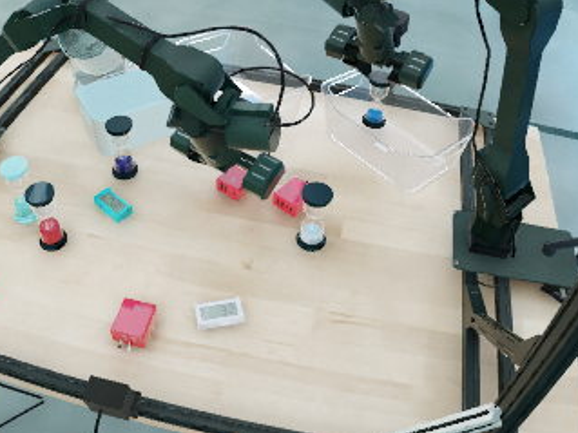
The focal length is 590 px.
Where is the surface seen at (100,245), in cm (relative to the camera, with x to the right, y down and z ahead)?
(-28.7, 4.5, 87.4)

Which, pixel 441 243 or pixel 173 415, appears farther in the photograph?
pixel 441 243

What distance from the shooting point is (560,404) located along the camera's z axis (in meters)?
0.723

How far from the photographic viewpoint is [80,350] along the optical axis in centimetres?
74.6

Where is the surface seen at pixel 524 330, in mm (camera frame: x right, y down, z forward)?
(342, 170, 811)

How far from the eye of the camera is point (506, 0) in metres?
0.644

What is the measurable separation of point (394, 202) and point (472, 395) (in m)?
0.376

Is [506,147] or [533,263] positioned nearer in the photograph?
[506,147]

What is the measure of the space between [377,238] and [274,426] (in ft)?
1.200

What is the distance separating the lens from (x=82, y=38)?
3.397 ft

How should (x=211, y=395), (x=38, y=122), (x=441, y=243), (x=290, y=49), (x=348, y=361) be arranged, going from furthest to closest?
(x=290, y=49), (x=38, y=122), (x=441, y=243), (x=348, y=361), (x=211, y=395)

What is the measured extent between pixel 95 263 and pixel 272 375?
1.033ft

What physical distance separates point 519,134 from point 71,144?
76.1 centimetres

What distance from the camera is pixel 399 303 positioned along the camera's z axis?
83.7 centimetres

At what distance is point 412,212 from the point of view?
969 mm

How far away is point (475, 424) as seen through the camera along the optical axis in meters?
0.552

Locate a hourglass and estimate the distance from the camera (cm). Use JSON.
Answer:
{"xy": [377, 86], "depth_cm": 103.3}

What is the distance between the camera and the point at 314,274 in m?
0.865
